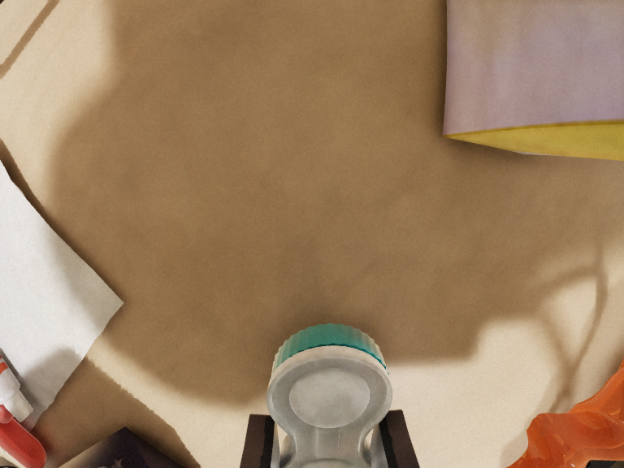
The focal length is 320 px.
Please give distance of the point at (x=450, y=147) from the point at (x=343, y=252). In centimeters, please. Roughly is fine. About 5 cm
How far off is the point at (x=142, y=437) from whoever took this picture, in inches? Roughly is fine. About 5 in
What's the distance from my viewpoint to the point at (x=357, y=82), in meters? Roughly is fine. About 0.08 m
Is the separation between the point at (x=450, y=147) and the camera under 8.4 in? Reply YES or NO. YES
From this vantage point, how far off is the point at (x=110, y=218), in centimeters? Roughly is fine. About 9 cm
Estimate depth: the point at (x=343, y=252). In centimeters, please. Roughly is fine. About 10 cm
